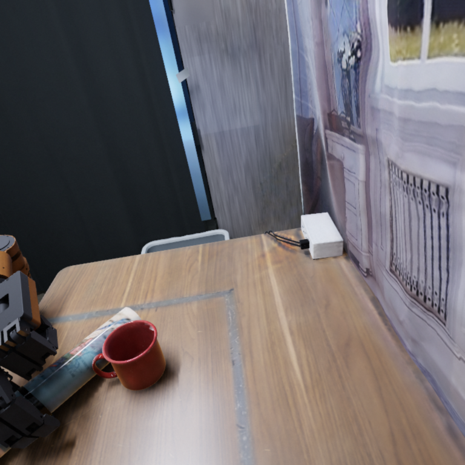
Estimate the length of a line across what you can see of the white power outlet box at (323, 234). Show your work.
True size ≈ 8.8 cm
Edges: (304, 237), (339, 233)
Size in pixels = √((339 − 304)² + (237 − 233)²) = 35 px
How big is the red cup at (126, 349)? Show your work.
True size ≈ 11.2 cm
Edges: (106, 337), (162, 372)
Size in pixels = √((162 − 106)² + (372 − 337)²) = 66 px
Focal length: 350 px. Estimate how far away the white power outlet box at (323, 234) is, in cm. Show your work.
Depth = focal length × true size / size in pixels = 350 × 8.8 / 35 = 88.0 cm
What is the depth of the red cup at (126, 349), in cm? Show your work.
Depth = focal length × true size / size in pixels = 350 × 11.2 / 66 = 59.4 cm
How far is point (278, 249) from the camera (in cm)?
87.1
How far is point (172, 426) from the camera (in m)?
0.523
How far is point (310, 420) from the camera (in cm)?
49.7
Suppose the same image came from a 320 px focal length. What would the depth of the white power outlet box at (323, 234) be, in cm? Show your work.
Depth = focal length × true size / size in pixels = 320 × 8.8 / 35 = 80.5 cm
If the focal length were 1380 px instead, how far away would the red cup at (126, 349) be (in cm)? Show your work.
Depth = focal length × true size / size in pixels = 1380 × 11.2 / 66 = 234.2 cm
